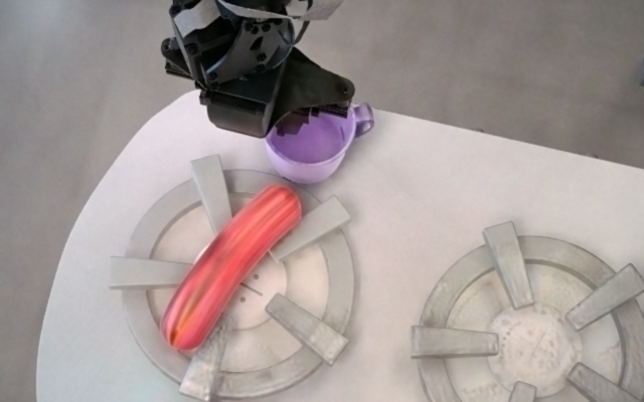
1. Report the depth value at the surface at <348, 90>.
Roughly 784 millimeters.
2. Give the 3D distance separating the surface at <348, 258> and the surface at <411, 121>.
That's roughly 94 millimeters.
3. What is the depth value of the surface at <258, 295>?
Somewhere near 857 millimeters.
